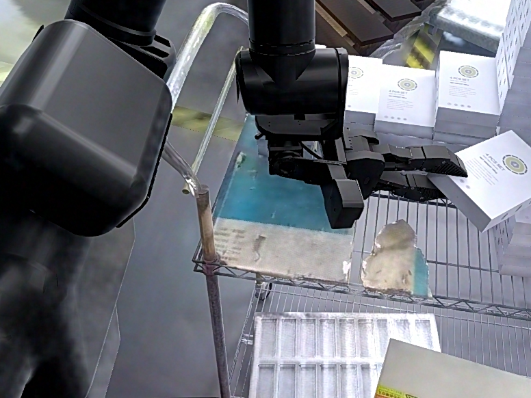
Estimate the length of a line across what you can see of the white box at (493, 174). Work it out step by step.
Actual size ≈ 12.0 cm
Endpoints: (476, 144), (516, 213)
Size in the image = √((516 - 476)² + (213 - 144)²) = 80 px
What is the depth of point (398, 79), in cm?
131.2
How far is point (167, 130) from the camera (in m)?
0.516
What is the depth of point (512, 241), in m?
1.079
